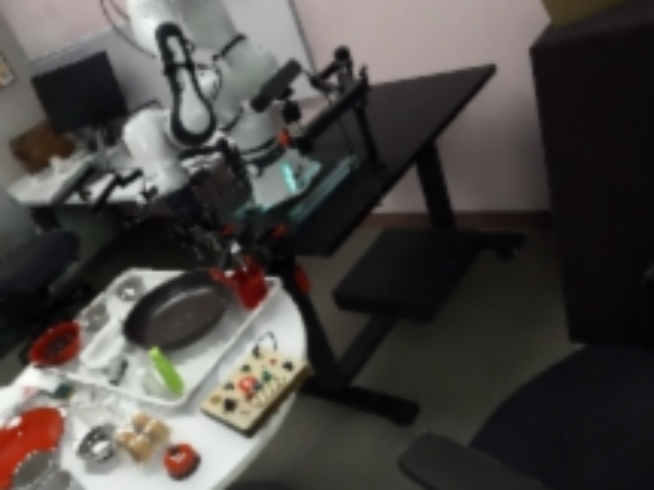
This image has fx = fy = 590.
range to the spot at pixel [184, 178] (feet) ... 4.3
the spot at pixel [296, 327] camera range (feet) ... 4.4
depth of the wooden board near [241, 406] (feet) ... 3.7
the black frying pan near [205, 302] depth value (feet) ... 5.0
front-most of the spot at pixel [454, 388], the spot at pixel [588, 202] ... spot at pixel [588, 202]
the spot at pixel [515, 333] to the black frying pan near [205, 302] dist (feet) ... 3.8
